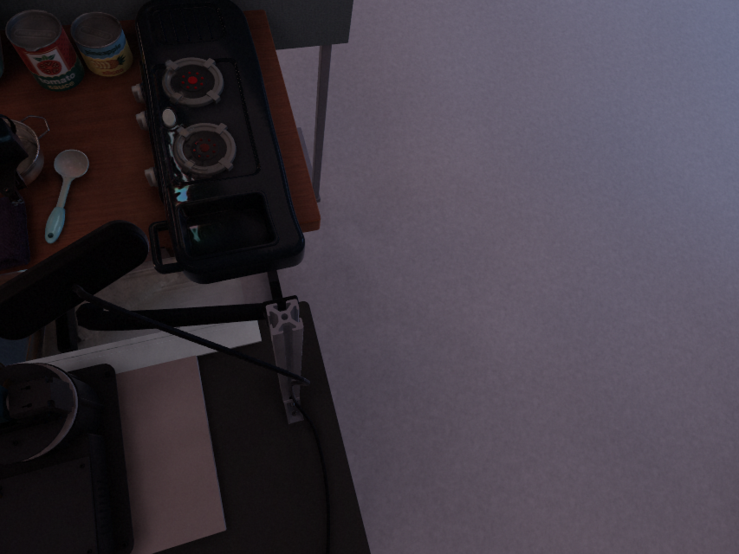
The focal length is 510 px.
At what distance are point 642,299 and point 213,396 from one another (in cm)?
141.2

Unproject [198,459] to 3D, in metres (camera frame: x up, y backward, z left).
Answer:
(-0.209, -0.589, 0.195)

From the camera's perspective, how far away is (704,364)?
4.995 feet

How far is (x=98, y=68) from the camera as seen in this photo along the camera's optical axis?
2.432ft

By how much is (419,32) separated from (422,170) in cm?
58.4

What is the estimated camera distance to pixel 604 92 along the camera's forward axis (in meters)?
1.861

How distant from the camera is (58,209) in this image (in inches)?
26.21

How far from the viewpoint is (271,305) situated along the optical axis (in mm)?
321

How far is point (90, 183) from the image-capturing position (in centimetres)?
69.4

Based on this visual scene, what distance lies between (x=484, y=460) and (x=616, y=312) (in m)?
0.627

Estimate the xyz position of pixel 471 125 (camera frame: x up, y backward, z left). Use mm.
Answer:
(517, -1722, -348)

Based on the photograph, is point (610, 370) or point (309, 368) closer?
point (309, 368)

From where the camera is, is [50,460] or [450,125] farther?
[450,125]

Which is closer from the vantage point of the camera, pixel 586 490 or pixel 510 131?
pixel 586 490

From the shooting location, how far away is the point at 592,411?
4.668 ft

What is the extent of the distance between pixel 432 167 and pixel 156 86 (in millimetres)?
1058

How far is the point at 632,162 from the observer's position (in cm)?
176.2
